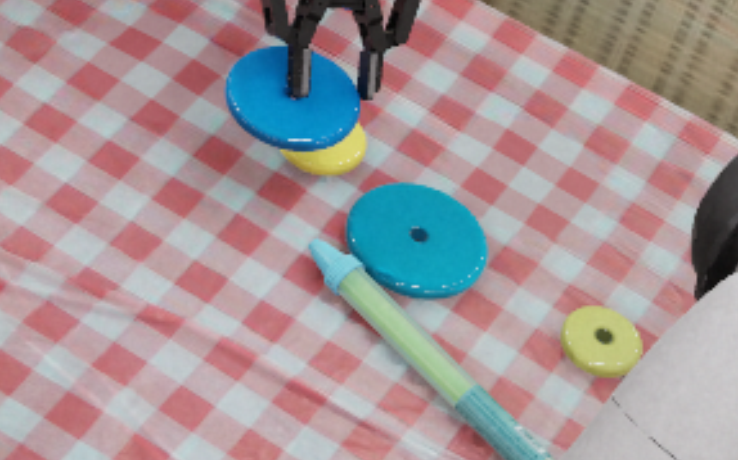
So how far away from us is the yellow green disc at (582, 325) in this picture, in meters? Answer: ~2.07 meters.
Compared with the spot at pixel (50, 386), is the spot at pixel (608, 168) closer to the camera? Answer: Nope.
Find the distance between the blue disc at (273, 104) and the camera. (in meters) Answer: ~2.03 meters.
